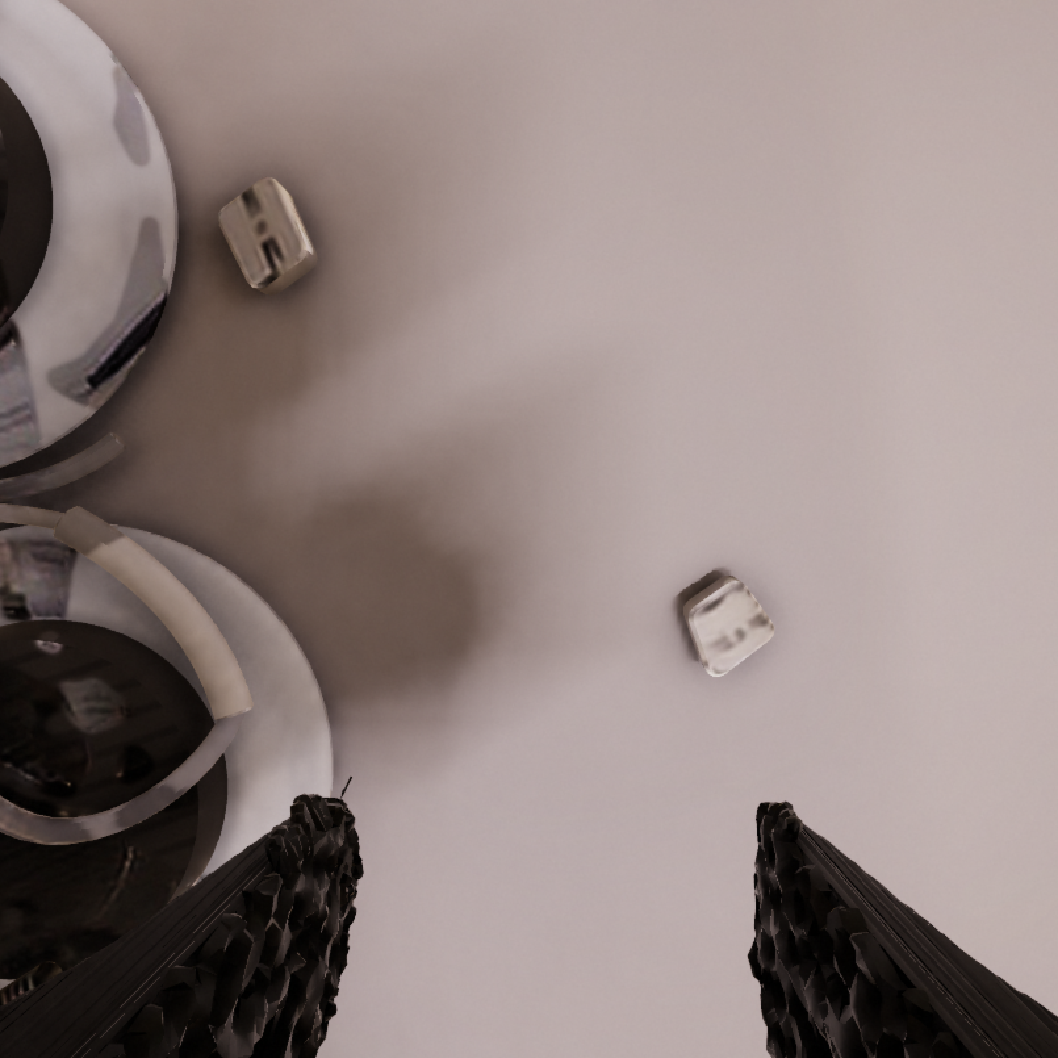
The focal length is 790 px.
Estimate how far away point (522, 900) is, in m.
0.202
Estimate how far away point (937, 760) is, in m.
0.199
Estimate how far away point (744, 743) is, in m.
0.199
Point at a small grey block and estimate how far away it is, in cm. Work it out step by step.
Position in the image: (723, 611)
Opposite edges: (700, 592), (746, 657)
Size in pixels = √((746 - 700)² + (657 - 592)²) = 80 px
Actual size ≈ 1.9 cm
Distance = focal length · actual size / size in pixels = 790 · 1.9 / 80 = 18.8 cm
